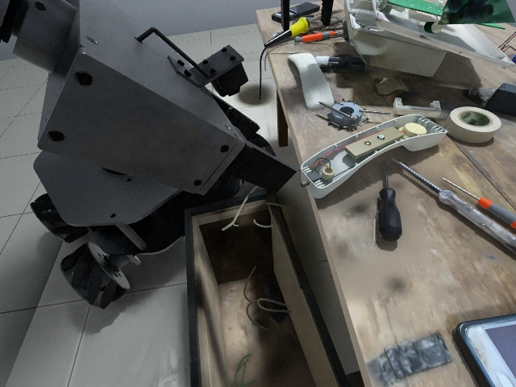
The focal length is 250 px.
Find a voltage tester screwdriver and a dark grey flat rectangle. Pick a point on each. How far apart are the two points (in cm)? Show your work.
Voltage tester screwdriver: pixel (474, 218), depth ≈ 26.9 cm
Dark grey flat rectangle: pixel (410, 362), depth ≈ 20.4 cm
Difference in the image plane ≈ 15.5 cm
Depth difference = 26.9 - 20.4 = 6.5 cm
Straight-line distance = sqrt(difference in the image plane^2 + depth difference^2) = sqrt(15.5^2 + 6.5^2) = 16.8 cm
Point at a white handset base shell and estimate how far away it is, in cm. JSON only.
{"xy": [371, 143], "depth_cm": 31.1}
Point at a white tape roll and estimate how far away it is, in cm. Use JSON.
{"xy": [484, 129], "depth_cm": 34.0}
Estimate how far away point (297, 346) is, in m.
0.65
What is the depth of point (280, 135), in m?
1.09
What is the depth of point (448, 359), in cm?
20.3
